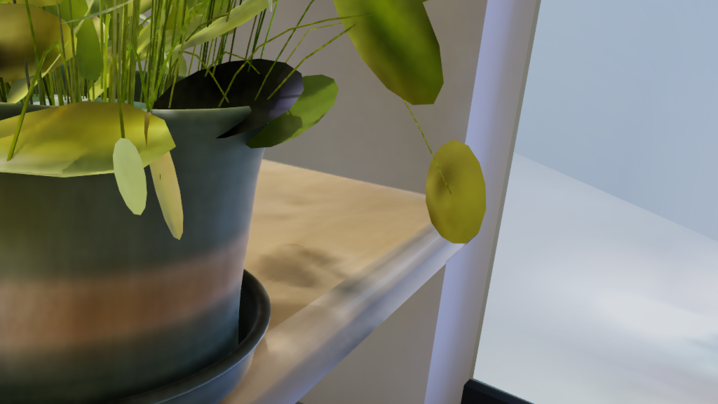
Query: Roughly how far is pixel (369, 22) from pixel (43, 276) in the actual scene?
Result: 0.11 metres
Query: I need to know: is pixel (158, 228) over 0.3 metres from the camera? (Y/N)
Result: N
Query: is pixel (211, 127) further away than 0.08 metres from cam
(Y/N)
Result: Y
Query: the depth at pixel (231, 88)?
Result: 0.19 metres
